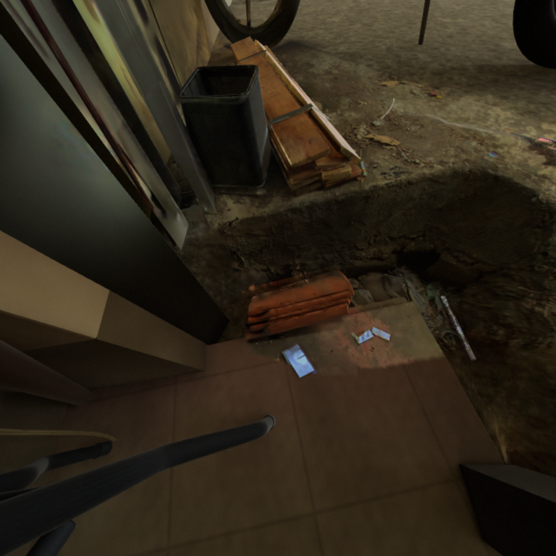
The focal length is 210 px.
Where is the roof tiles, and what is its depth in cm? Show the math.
Position in the image: (255, 332)
Endpoints: (244, 333), (348, 309)
Apparent size = √((348 − 244)² + (333 − 309)²) = 107 px
True size ≈ 28.5 cm
Distance = focal length × true size / apparent size = 210 × 28.5 / 107 = 55.9 cm
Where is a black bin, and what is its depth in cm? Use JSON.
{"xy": [229, 130], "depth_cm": 44.4}
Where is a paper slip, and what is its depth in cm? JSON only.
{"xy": [296, 351], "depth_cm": 58.7}
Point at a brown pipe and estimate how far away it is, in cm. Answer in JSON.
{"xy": [38, 381], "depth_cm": 28.4}
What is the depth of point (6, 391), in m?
0.45
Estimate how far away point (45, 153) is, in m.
0.20
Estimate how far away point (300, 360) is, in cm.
57.4
